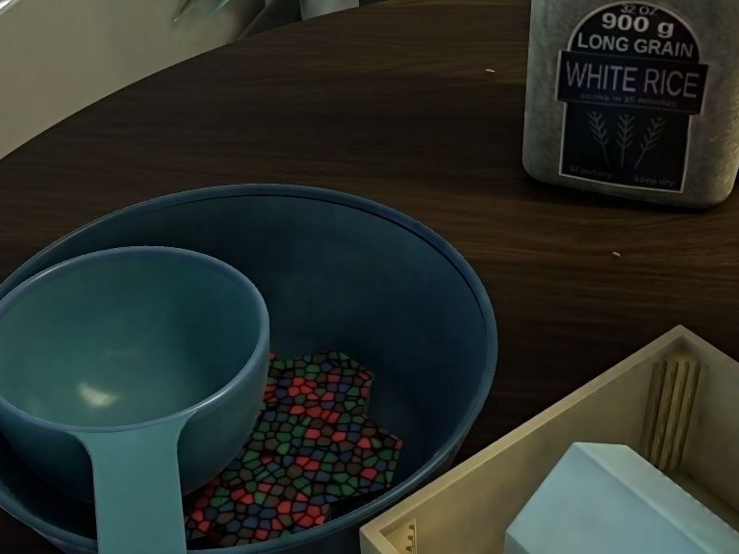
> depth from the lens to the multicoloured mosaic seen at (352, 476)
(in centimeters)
35.8 cm.
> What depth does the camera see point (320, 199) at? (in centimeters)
The camera is 40.6 cm from point (320, 199).
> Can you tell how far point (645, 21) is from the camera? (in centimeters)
Close to 43.8 cm.
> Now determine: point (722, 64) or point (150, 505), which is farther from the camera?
Point (722, 64) is the more distant one.
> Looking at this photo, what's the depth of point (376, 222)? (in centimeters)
Point (376, 222) sits about 39.6 cm away.
